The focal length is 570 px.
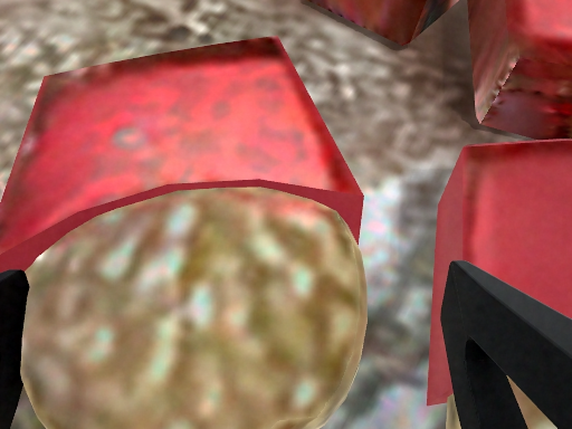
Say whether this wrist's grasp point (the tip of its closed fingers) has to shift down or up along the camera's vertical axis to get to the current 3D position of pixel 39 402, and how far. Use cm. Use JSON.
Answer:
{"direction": "down", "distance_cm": 1.8}

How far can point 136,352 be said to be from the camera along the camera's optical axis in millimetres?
99

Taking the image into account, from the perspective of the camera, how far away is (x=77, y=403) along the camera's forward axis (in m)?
0.10

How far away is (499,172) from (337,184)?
0.04m

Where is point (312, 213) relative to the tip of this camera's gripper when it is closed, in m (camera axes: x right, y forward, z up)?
(0.015, 0.003, 0.015)

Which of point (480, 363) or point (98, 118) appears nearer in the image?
point (480, 363)

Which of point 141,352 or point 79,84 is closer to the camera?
point 141,352

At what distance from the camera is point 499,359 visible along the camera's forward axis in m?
0.08

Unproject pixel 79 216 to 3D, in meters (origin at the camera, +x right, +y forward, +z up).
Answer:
(-0.040, 0.111, 0.000)

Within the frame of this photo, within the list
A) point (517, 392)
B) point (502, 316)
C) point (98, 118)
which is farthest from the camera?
point (98, 118)

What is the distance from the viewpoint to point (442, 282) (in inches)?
5.04

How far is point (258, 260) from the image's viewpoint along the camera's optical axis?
4.14 inches

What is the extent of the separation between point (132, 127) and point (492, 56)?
0.09 metres

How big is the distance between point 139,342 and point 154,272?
13 millimetres

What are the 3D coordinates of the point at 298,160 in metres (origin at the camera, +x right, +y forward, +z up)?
(0.003, 0.114, 0.011)

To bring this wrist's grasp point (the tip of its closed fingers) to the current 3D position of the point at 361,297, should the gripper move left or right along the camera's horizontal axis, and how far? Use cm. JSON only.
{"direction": "right", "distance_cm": 2.4}

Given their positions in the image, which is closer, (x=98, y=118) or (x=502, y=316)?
(x=502, y=316)

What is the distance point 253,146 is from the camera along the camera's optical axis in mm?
116

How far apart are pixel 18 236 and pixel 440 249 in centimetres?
9.2

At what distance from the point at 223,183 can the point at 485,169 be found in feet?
0.18

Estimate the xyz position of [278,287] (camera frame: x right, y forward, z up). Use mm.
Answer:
(-1, 103, -13)

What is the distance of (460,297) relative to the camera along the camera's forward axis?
9.8cm

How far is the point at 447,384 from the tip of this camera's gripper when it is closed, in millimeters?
44

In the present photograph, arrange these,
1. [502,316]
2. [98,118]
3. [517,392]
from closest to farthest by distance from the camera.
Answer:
1. [502,316]
2. [517,392]
3. [98,118]

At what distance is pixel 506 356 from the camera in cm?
7.9

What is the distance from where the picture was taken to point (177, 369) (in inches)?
3.85

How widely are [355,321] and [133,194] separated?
0.161 ft
